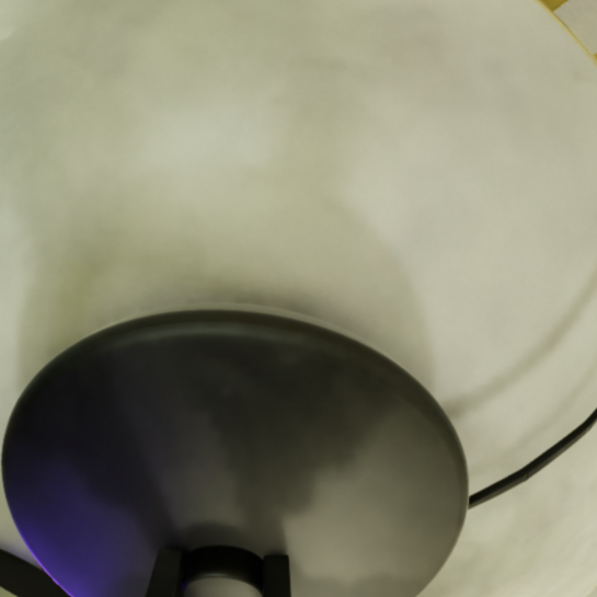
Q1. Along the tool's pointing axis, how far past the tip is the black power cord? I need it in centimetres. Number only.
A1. 1.3

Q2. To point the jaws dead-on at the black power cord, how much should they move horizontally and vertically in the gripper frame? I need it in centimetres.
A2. right by 11.2 / up by 2.0

